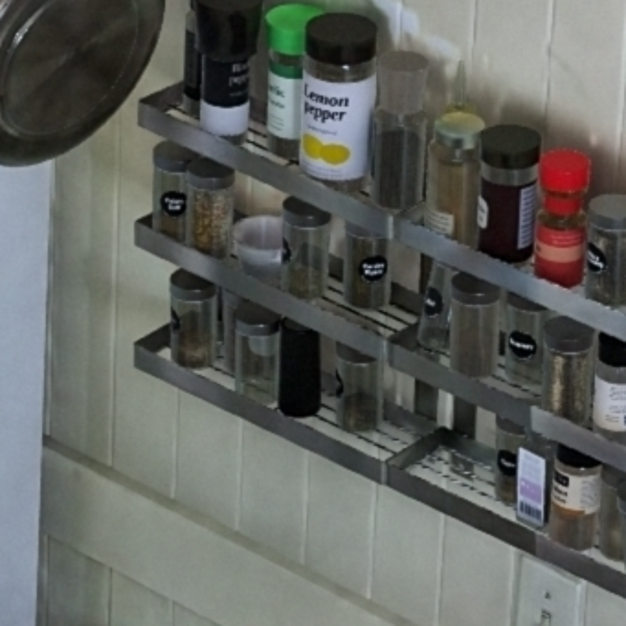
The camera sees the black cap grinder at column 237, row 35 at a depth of 15 feet.
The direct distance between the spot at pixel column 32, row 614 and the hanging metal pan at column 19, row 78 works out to 3 feet.
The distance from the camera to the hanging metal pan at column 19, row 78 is 14 feet.
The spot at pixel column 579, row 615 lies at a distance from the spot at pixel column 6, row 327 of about 2 feet.
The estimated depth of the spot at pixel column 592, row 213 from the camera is 14 feet.
